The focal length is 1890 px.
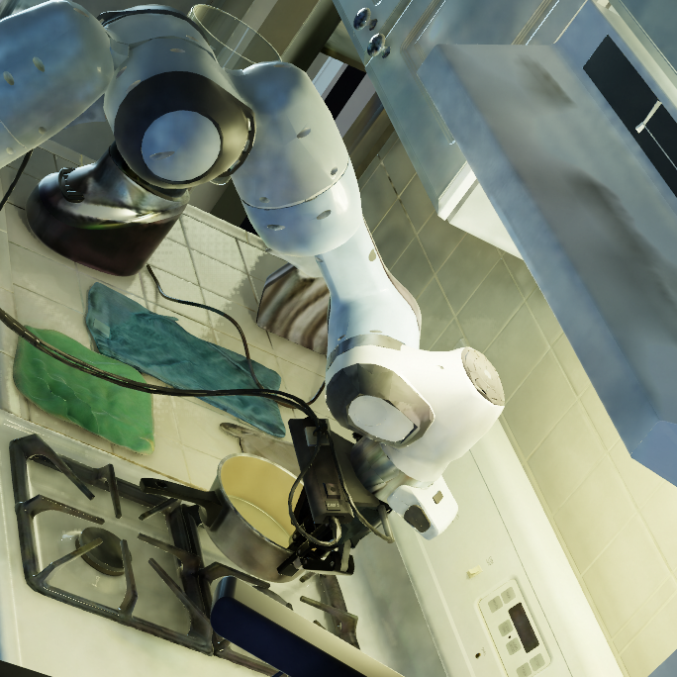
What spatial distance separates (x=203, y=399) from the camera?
2503 mm

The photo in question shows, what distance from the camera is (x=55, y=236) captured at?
2581 mm

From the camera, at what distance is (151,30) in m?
1.682

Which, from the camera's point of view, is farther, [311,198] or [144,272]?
[144,272]

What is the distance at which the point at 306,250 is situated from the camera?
1.771m

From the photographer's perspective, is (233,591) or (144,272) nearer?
(233,591)

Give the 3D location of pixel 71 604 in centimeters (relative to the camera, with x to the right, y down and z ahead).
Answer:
(-28.1, 28.0, 197.8)

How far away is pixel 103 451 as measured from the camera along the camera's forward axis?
7.406ft

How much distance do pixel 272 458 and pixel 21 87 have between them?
963 mm

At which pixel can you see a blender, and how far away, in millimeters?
[78,211], 2582 millimeters

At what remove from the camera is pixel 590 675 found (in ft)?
6.465

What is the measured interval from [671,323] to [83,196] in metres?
1.196

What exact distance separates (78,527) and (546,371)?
2.113ft

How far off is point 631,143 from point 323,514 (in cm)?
48.3

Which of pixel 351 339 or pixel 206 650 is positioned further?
pixel 206 650

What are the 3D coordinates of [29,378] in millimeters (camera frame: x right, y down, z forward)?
(-375, 49, 2286)

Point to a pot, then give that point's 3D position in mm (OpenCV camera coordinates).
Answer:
[264, 525], at (-86, 219, 2203)

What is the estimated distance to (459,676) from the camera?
2.088 meters

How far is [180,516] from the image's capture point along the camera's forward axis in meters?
2.245
